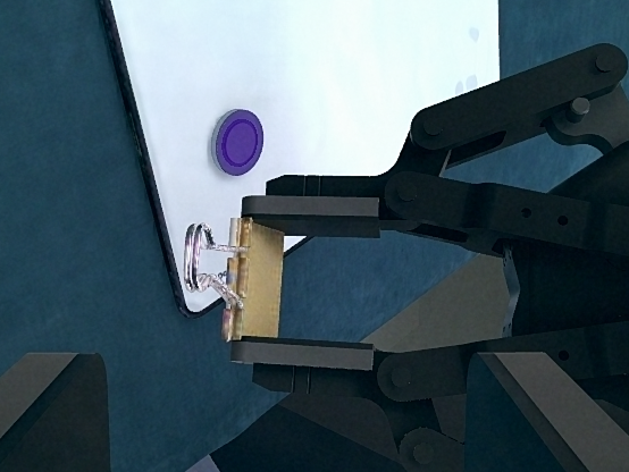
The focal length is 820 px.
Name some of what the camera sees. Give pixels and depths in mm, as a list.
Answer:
- yellow binder clip (258,252): 222 mm
- purple magnet (241,134): 370 mm

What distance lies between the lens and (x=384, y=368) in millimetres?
205

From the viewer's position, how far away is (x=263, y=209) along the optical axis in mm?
217

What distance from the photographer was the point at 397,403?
0.682ft

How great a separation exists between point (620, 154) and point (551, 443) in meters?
0.168

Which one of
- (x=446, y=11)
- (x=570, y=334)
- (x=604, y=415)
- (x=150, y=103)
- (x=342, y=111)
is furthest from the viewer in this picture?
(x=446, y=11)

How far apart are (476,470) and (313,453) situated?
649 mm

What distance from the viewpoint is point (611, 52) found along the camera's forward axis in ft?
0.704

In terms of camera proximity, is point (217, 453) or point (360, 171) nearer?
point (360, 171)

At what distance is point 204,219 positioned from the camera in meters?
0.375

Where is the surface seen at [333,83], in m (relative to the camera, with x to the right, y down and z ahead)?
(0.010, -0.080, 0.424)

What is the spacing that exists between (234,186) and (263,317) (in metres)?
0.170

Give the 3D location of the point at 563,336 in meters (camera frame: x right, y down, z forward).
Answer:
(0.060, 0.024, 0.197)

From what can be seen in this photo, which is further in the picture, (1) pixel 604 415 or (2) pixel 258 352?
(2) pixel 258 352

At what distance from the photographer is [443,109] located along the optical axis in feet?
0.710

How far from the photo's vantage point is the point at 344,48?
0.424m

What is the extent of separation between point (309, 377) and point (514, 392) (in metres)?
0.145

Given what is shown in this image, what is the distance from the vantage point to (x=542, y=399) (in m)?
0.068
